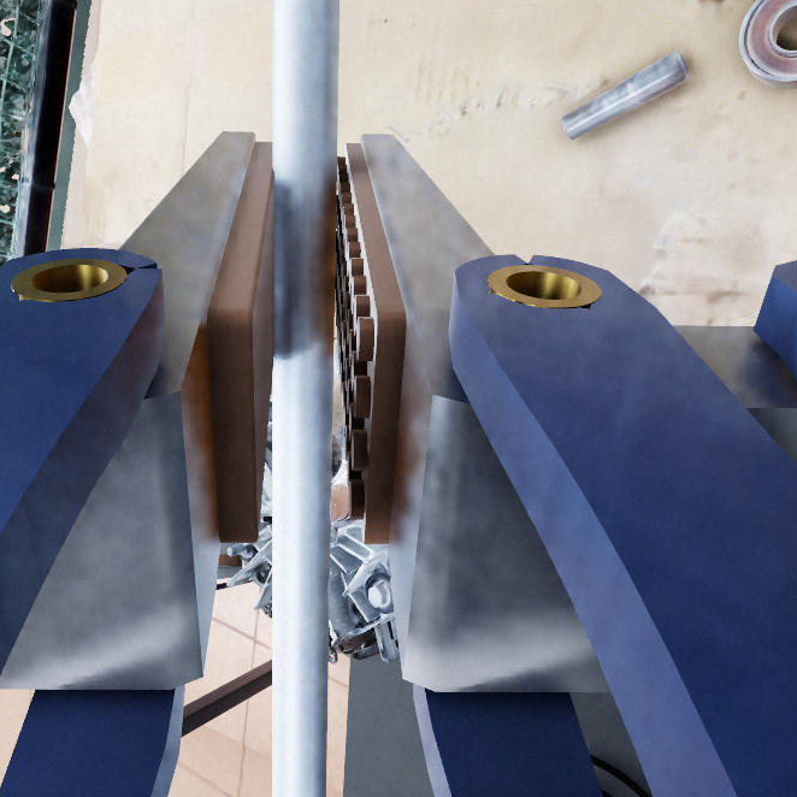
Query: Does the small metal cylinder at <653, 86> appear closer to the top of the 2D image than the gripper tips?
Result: Yes.
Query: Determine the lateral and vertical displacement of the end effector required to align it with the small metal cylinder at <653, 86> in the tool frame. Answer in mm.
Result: 144 millimeters right / 19 millimeters down.
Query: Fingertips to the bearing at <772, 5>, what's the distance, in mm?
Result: 290 millimeters.
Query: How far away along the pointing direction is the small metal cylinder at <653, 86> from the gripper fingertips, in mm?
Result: 239 millimeters.
